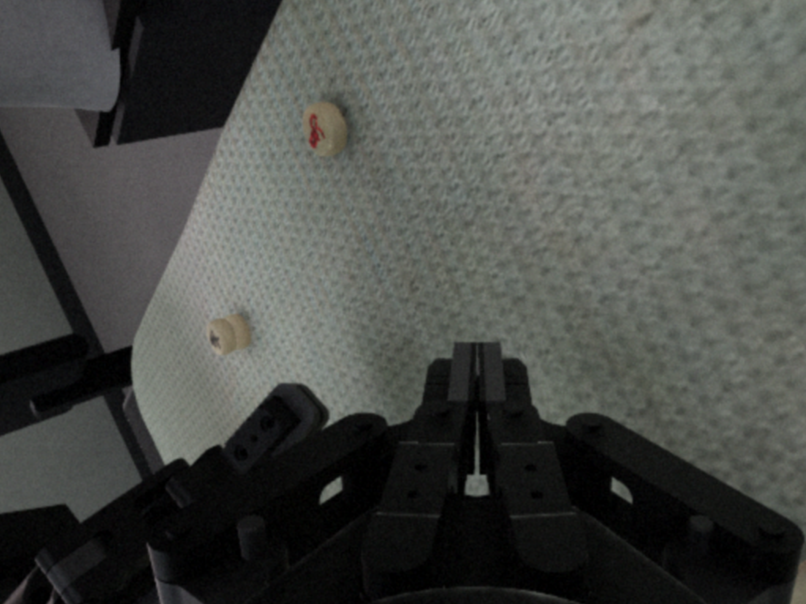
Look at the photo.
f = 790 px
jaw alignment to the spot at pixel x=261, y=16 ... 6.2 inches left, 2.9 inches up
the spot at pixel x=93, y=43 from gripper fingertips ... 17.7 inches
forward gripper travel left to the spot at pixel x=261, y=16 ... 16.2 inches
